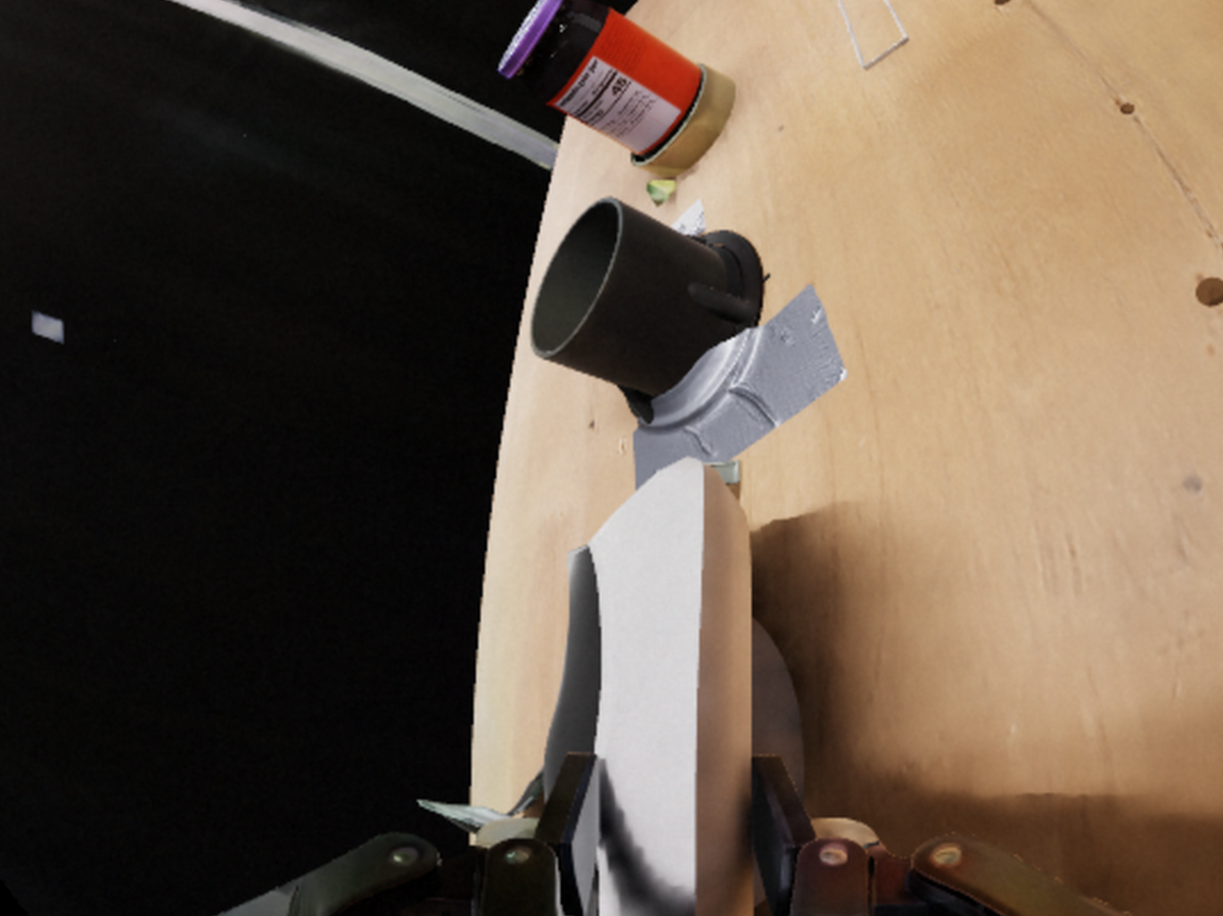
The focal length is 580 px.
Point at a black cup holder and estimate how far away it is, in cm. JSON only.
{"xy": [645, 338], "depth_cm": 23.7}
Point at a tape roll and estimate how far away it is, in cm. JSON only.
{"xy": [679, 146], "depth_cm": 32.6}
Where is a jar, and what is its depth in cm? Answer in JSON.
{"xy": [627, 103], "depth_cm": 30.5}
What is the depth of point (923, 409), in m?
0.167
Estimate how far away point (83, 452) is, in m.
0.348
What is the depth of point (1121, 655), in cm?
9.6
